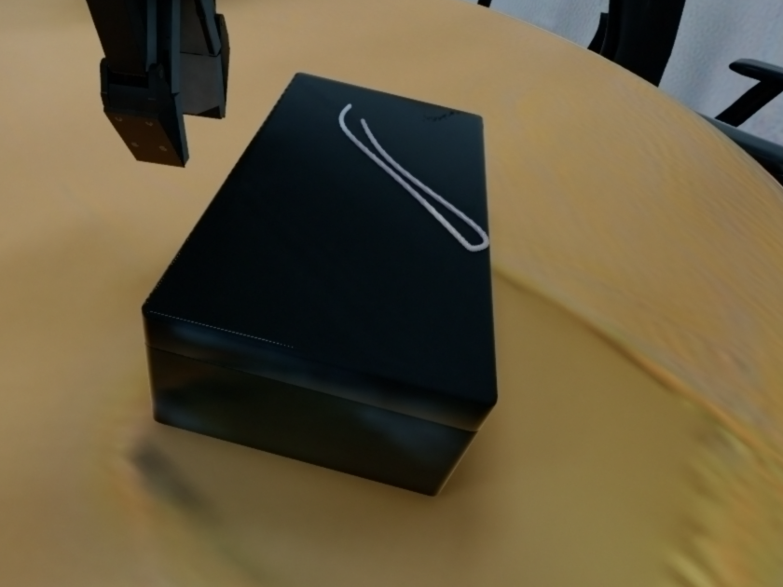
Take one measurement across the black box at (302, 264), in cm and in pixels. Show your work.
Real span ~ 13.9 cm
Opposite edges: (189, 234), (494, 316)
Span in the image = sqrt((494 - 189)**2 + (316 - 234)**2) = 316 px
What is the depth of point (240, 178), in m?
0.28
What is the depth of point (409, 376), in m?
0.20
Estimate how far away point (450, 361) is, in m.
0.21
